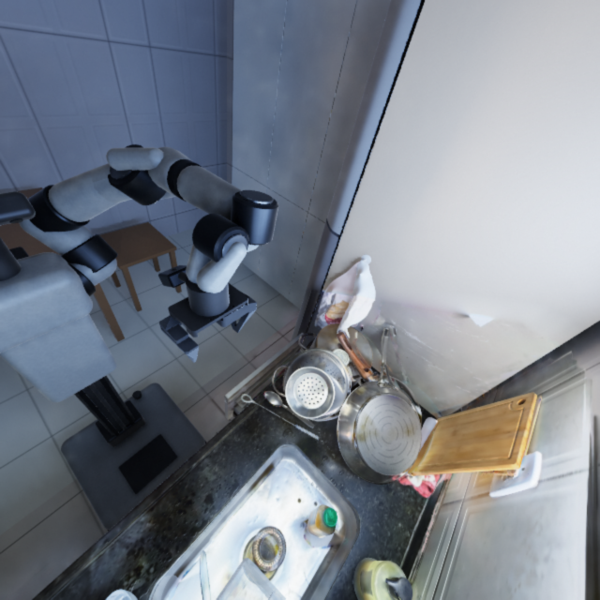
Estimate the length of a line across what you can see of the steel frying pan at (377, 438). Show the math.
Actual span: about 23.1 cm
Edge pixels: (337, 422), (408, 398)
Span in the image = sqrt((408 - 337)^2 + (422 - 398)^2) = 75 px
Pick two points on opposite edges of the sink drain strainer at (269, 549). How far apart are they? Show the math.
Actual span: about 8.6 cm
Edge pixels: (252, 549), (284, 549)
Span in the image = 284 - 252 = 32 px
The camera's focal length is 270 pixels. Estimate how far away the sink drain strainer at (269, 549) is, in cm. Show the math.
Depth = focal length * actual span / span in the image = 270 * 8.6 / 32 = 72.6 cm
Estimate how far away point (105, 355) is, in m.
0.753
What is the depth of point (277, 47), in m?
1.433
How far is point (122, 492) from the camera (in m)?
1.155
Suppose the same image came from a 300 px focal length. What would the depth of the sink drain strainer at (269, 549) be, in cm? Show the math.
Depth = focal length * actual span / span in the image = 300 * 8.6 / 32 = 80.6 cm
